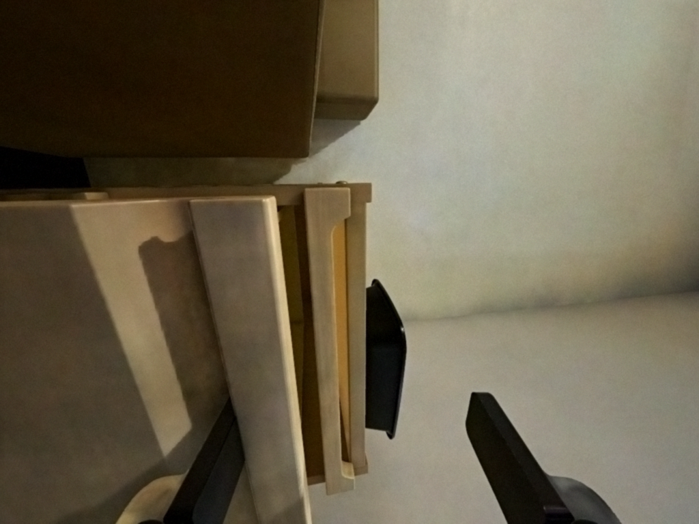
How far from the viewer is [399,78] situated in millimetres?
688

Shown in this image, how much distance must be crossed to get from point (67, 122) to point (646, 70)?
60.74 inches

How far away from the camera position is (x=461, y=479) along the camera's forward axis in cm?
40.5

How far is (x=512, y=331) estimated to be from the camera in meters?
0.831

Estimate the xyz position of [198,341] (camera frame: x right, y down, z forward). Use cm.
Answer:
(-5.3, 2.8, 8.3)

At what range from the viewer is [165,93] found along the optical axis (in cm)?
24.4

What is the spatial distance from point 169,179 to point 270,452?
2.618ft

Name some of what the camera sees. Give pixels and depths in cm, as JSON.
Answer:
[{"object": "nightstand drawer", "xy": [323, 223], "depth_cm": 19.8}]

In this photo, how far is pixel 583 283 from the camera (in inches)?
39.74

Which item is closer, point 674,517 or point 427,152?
point 674,517

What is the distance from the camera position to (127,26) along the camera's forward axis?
150 millimetres

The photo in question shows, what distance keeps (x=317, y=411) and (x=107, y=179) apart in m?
0.794

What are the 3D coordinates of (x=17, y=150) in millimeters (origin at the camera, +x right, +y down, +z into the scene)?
(-799, -269, 571)

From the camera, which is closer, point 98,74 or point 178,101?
point 98,74

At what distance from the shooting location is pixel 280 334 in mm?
74

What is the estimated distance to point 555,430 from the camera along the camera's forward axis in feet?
1.588

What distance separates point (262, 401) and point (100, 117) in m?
0.443

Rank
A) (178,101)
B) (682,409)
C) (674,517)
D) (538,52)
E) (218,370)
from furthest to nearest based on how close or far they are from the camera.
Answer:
1. (538,52)
2. (682,409)
3. (674,517)
4. (178,101)
5. (218,370)
